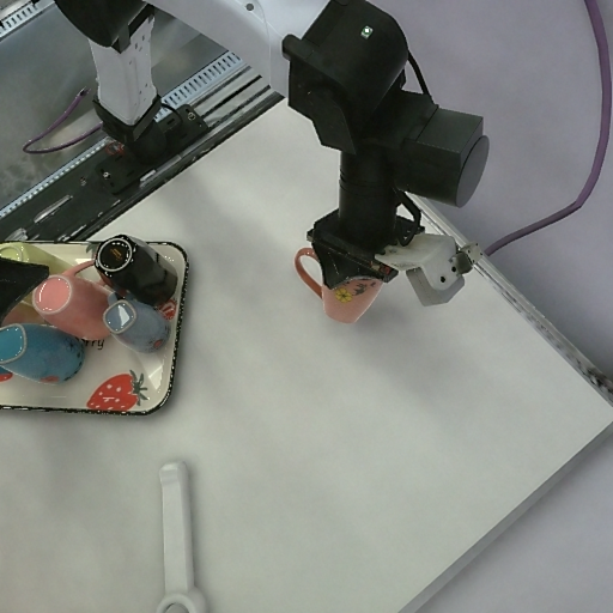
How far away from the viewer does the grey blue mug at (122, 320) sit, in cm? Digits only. 57.3
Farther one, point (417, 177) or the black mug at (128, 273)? black mug at (128, 273)
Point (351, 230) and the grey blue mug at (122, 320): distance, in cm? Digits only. 33.8
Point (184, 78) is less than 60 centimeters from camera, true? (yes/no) no
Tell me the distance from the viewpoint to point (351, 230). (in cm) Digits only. 41.8
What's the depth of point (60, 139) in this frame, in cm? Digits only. 78.0
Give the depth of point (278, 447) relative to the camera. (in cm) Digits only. 59.6
